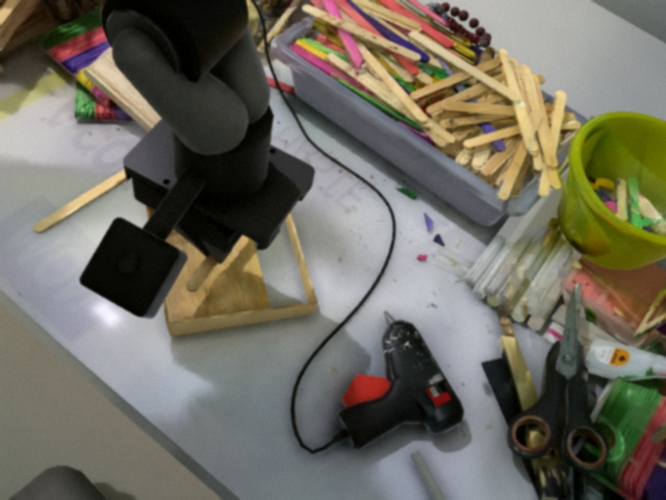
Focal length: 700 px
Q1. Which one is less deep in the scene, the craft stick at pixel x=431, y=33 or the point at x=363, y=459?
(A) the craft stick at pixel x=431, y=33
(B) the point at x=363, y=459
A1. B

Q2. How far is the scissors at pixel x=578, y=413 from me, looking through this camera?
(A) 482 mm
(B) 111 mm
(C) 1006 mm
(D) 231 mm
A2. A

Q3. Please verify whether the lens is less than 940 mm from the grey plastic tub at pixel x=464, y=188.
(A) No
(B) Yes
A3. B

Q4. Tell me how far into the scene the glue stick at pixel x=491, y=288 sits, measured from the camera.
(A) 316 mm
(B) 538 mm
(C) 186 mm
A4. B

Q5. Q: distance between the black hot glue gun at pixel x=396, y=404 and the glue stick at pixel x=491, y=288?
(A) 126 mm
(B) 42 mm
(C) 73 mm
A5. A

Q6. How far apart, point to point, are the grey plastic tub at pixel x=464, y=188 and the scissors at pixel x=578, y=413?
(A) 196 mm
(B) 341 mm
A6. A

